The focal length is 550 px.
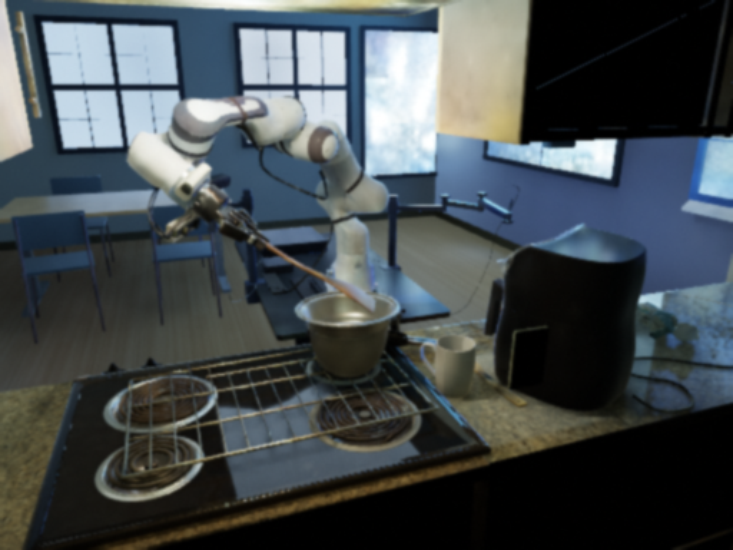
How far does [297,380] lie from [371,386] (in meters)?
0.179

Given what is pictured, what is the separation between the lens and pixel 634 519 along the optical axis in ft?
4.157

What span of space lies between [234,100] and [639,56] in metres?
0.833

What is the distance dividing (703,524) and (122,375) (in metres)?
1.478

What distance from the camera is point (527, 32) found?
2.671ft

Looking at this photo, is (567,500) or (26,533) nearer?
(26,533)

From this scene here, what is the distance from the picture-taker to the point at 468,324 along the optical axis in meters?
1.662

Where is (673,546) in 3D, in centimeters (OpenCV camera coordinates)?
(75.5, 66.7, 135.4)

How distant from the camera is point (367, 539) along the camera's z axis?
1050mm

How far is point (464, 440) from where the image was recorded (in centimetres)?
108.2

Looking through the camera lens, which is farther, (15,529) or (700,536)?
(700,536)

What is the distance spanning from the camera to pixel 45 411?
1.211 m

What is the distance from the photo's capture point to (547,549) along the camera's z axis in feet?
3.914

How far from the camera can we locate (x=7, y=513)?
920mm

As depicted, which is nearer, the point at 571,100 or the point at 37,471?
the point at 571,100

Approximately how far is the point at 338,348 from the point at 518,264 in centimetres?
43.6

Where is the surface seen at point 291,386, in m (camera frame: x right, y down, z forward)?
(-0.175, 0.259, 1.285)
